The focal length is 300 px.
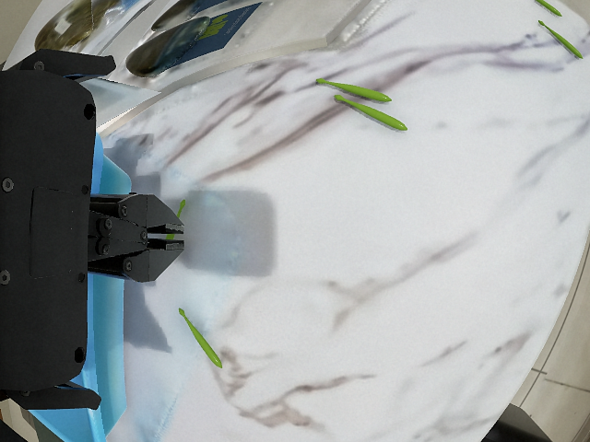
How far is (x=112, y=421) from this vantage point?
0.153 m

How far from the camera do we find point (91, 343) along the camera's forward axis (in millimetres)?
129

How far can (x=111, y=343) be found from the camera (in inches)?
6.35

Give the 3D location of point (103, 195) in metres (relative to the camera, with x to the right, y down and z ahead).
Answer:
(-0.084, -0.011, 0.110)

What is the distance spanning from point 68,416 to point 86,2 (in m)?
0.354

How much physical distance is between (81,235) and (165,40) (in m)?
0.170

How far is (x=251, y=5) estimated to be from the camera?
6.23 inches

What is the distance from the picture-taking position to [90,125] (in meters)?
0.061

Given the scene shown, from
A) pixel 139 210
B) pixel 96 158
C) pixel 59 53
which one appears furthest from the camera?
pixel 96 158

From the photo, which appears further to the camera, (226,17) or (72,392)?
(226,17)

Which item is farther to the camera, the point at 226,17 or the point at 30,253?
the point at 226,17

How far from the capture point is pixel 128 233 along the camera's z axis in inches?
4.10

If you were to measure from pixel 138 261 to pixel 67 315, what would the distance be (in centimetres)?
5.8

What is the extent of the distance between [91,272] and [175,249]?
0.169ft

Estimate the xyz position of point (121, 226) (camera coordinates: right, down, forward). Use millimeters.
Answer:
(-66, 2, 99)

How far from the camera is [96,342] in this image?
0.469ft

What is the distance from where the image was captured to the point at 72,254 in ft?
0.188
